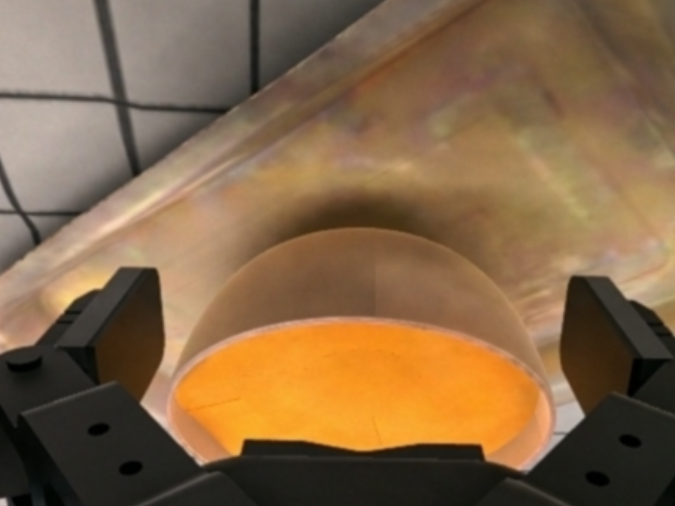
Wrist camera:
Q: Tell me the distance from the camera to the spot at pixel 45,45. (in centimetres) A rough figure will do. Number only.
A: 18
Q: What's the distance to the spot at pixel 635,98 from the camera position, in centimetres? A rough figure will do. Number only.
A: 19
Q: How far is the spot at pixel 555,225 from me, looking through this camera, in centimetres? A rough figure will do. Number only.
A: 23
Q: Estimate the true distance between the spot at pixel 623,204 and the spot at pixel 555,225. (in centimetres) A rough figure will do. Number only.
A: 2
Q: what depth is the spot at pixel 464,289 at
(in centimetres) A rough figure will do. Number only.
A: 19
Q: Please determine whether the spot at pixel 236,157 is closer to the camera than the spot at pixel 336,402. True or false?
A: true
